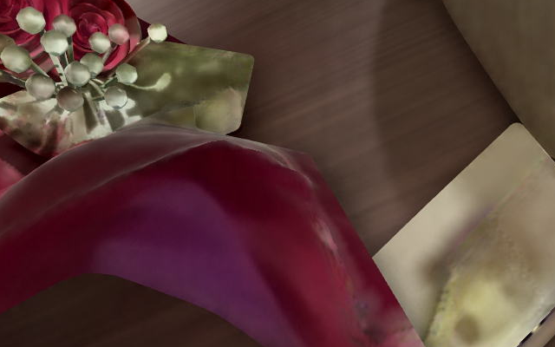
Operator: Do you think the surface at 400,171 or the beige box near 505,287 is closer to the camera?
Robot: The beige box near 505,287 is closer.
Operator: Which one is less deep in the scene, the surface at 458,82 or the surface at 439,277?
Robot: Pretty sure it's the surface at 439,277.
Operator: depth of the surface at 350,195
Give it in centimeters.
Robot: Around 17.1 cm.
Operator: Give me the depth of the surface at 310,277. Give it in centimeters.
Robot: Its depth is about 11.5 cm.
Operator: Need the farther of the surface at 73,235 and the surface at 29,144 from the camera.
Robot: It's the surface at 29,144.
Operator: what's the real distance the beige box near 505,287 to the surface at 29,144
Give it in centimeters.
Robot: It comes to 15.4 cm.
